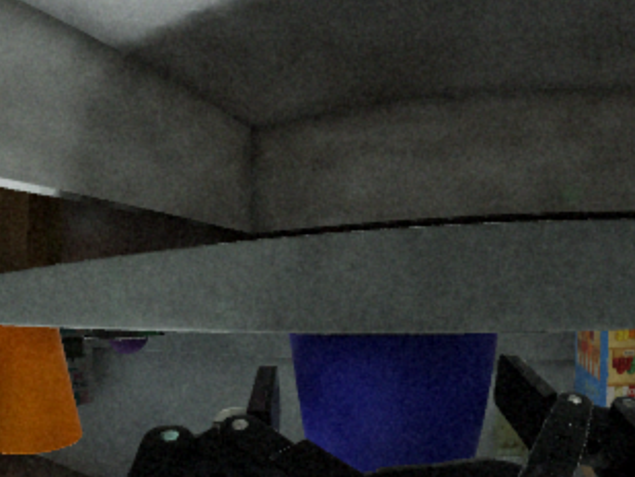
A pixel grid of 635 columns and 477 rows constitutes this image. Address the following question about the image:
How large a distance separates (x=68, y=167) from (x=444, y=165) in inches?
9.71

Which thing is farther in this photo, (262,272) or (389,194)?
(389,194)

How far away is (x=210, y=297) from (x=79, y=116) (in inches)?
5.60

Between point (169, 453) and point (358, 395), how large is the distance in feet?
0.18

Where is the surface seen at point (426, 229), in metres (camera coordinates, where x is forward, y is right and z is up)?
(0.110, 0.028, 0.003)

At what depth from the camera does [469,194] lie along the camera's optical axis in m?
0.30

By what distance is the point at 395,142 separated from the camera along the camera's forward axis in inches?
12.71

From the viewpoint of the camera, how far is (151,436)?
0.10m

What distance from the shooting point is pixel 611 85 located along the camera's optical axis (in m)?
0.26

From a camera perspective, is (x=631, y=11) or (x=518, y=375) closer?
(x=518, y=375)

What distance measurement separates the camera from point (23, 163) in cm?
16.6

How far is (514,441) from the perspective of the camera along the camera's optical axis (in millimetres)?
633

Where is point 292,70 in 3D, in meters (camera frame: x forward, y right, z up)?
(0.277, -0.015, 0.113)

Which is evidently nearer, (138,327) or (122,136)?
(138,327)

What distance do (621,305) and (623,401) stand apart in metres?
0.04

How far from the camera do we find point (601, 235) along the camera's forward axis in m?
0.09

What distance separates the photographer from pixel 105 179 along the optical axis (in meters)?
0.21
